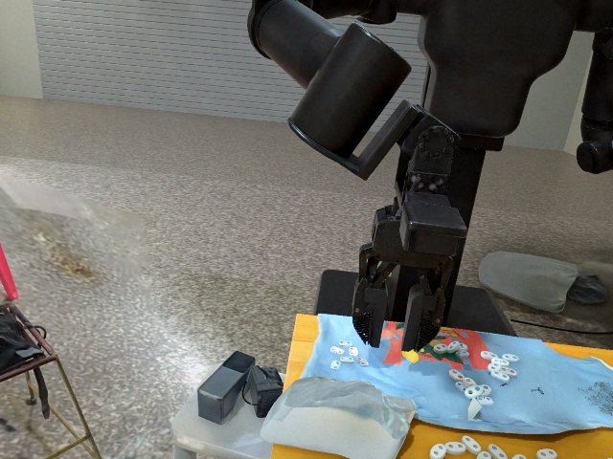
camera depth of the point at (x=359, y=456) (cm) = 44.9
viewer distance to the translucent plastic bag at (x=369, y=431) (cm) = 45.3
distance camera to the dark grey power adapter at (x=218, y=389) (cm) = 80.8
the rack at (x=44, y=360) distance from the point at (x=269, y=404) (cm) = 43.3
estimated depth of the rack at (x=44, y=360) (cm) = 85.7
shallower of the point at (x=374, y=300) and the point at (x=269, y=404) = point at (x=374, y=300)
lens-to-point at (x=36, y=335) distance (cm) = 91.8
camera-nearest of the point at (x=420, y=260) and the point at (x=483, y=351) = point at (x=420, y=260)
